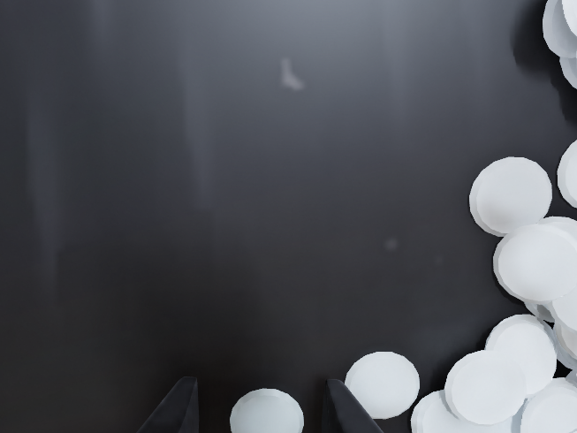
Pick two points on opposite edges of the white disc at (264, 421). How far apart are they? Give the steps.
True span ≈ 1.6 cm
Endpoints: (229, 421), (303, 421)
Span in the image = 303 - 229 = 74 px
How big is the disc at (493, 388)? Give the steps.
True span ≈ 1.6 cm
Endpoints: (444, 388), (526, 388)
Span in the image = 526 - 444 = 82 px
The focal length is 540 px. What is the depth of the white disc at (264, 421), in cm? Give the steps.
Depth = focal length * true span / span in the image = 540 * 1.6 / 74 = 11.7 cm
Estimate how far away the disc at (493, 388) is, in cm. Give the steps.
Depth = focal length * true span / span in the image = 540 * 1.6 / 82 = 10.5 cm
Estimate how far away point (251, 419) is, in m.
0.11
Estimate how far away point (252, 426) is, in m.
0.11
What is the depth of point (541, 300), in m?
0.10
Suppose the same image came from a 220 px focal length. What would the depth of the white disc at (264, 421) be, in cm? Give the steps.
Depth = focal length * true span / span in the image = 220 * 1.6 / 74 = 4.8 cm
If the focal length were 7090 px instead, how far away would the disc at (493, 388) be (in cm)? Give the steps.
Depth = focal length * true span / span in the image = 7090 * 1.6 / 82 = 138.3 cm
